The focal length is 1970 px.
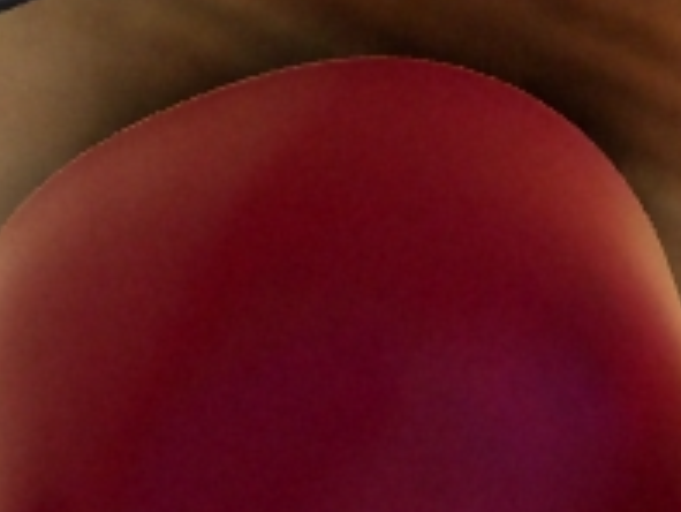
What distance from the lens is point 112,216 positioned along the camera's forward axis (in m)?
0.10

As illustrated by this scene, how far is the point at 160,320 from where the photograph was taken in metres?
0.09

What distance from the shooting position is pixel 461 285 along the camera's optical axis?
0.09 m

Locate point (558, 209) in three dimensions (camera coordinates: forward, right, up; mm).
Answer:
(97, 11, 2)

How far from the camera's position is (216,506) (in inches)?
3.26

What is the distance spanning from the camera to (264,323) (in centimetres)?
8.7

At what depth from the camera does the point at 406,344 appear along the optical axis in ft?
0.28

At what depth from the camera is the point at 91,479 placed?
0.09 metres

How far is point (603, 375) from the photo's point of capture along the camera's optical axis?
89 millimetres

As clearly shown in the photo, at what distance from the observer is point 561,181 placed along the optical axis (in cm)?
10.0

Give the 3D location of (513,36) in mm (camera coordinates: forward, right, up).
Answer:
(107, 9, 12)

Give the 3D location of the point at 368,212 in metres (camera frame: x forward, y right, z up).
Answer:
(0.092, 0.001, 0.002)
